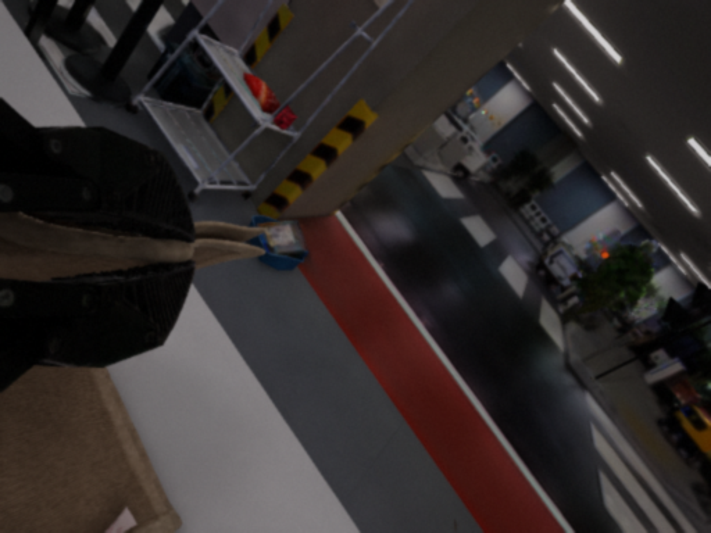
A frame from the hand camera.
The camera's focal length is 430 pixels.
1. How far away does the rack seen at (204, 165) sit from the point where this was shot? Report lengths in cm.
That's 203 cm.
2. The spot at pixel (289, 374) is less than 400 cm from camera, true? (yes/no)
yes
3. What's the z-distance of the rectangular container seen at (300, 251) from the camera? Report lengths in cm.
It's 214 cm away.
